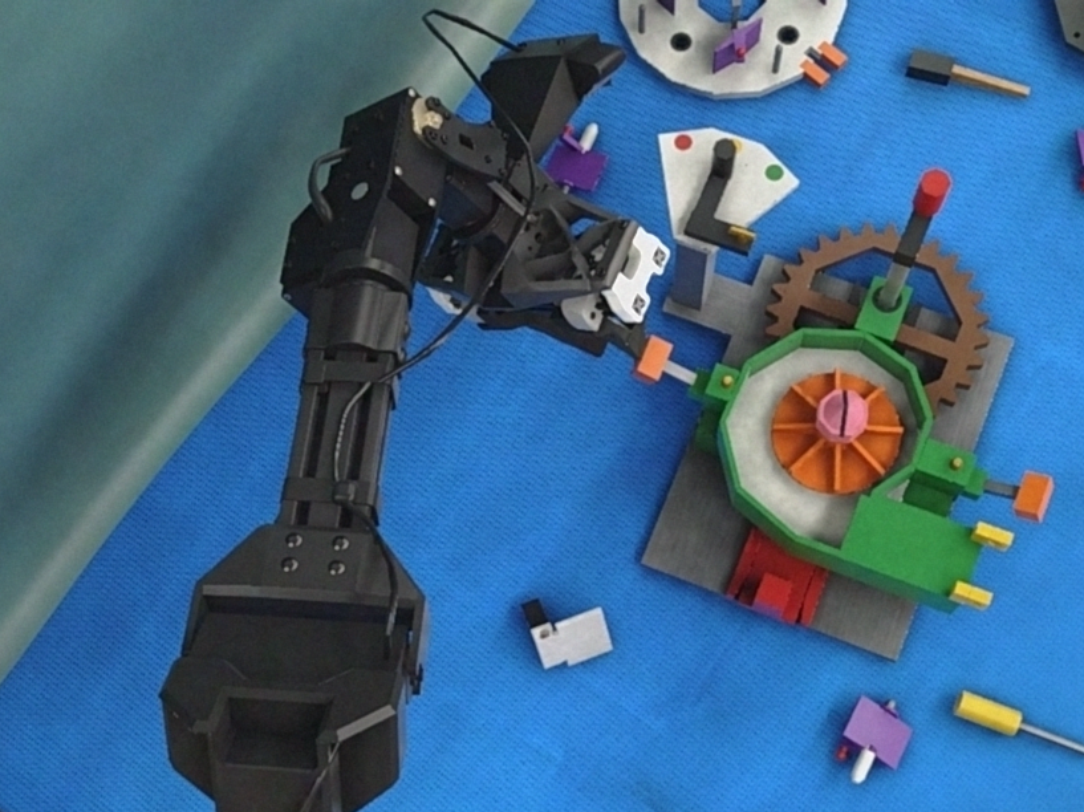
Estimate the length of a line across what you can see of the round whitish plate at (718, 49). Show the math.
Actual size ~ 13.4 cm
Opposite edges: (632, 49), (836, 49)
Apparent size = 836 - 632 = 204 px
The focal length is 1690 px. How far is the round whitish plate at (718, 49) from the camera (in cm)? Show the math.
Depth = focal length * actual size / apparent size = 1690 * 13.4 / 204 = 111.0 cm
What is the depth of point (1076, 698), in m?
1.003
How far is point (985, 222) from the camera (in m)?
1.084
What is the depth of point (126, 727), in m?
1.052
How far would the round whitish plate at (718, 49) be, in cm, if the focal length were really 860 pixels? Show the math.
Depth = focal length * actual size / apparent size = 860 * 13.4 / 204 = 56.5 cm
